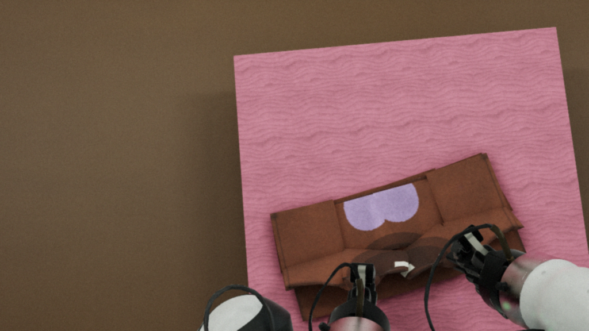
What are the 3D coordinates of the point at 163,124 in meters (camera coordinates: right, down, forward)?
(-0.190, -0.060, 1.904)

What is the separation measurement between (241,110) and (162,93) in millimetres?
176

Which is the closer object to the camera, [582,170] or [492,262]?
[492,262]

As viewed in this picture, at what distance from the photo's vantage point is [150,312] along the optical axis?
1824 millimetres

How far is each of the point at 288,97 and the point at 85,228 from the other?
34.9 cm

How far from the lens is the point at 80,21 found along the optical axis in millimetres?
1959

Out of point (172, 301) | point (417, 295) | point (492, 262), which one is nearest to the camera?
point (492, 262)

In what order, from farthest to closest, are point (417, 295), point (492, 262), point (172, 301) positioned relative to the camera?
point (172, 301) → point (417, 295) → point (492, 262)

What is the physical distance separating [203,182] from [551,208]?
0.49m

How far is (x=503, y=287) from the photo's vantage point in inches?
57.60

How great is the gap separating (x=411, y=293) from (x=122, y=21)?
612 mm

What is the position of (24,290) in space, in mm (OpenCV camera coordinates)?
(-380, 176, 1843)

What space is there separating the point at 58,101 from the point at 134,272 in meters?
0.28

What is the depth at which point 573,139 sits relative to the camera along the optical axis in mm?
1865

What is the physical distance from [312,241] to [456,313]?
0.21 meters

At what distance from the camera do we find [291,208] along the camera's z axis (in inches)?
68.89

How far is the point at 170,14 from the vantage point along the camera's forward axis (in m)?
1.95

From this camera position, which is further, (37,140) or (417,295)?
(37,140)

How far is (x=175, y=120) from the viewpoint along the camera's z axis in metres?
1.91

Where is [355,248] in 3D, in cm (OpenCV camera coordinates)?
(7.9, 10.9, 171.5)

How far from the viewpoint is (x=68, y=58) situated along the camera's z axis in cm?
194.3

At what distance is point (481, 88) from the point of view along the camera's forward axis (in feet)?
5.86

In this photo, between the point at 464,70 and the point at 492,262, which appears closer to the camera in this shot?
the point at 492,262
